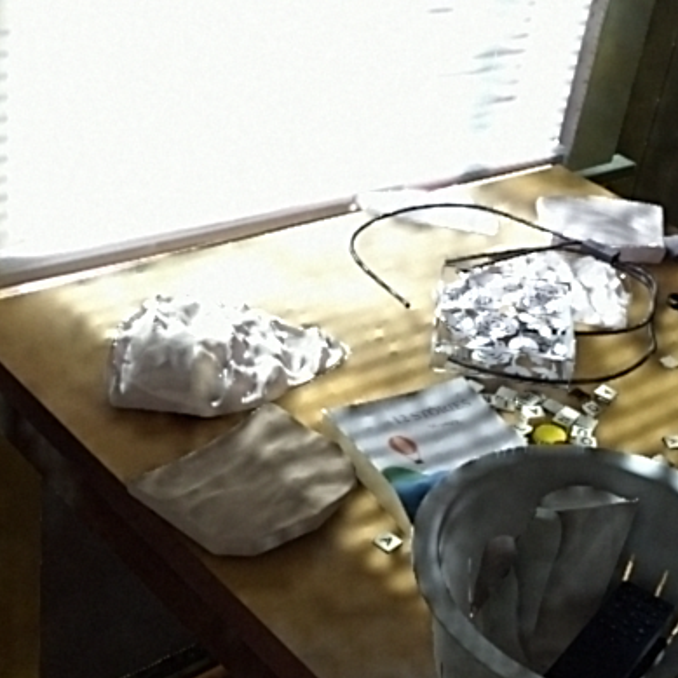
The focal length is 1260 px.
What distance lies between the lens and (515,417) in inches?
48.03

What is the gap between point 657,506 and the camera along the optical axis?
897mm

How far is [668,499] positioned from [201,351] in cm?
45.8

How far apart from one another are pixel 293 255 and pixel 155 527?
0.49 metres

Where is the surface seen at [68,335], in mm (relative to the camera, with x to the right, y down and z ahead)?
(-259, -3, 1244)

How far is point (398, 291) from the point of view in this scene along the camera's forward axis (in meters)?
1.40

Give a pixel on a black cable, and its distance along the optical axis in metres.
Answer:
(596, 253), 1.499 metres

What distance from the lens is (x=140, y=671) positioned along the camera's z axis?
1.81m

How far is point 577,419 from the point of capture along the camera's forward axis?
1.23 metres

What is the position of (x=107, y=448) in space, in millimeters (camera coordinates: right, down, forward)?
(-197, 94, 1100)

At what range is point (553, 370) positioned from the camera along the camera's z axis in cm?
129.2

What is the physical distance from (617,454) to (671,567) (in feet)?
0.30

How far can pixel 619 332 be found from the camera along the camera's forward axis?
1.37 metres

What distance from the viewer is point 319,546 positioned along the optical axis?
1.02 meters
